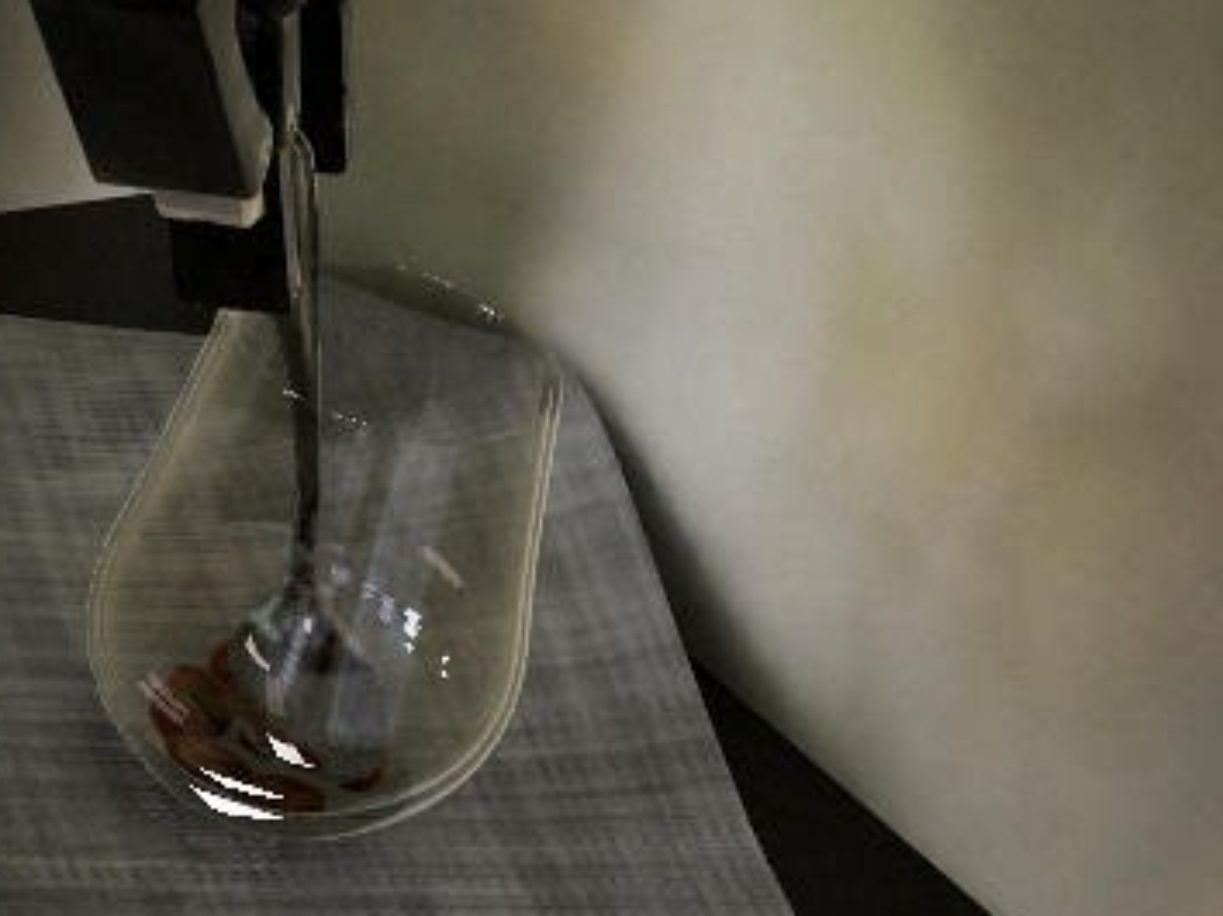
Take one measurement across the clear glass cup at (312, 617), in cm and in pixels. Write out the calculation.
Real size ≈ 12.0 cm
Edge pixels: (214, 818), (473, 293)
Apparent size = √((473 - 214)² + (818 - 293)²) = 585 px
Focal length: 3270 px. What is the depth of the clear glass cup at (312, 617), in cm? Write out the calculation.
Depth = focal length × real size / apparent size = 3270 × 12.0 / 585 = 67.1 cm
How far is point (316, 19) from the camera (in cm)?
57.7
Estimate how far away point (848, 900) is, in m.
0.72
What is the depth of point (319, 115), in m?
0.59
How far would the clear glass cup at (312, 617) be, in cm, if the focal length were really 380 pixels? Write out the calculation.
Depth = focal length × real size / apparent size = 380 × 12.0 / 585 = 7.8 cm
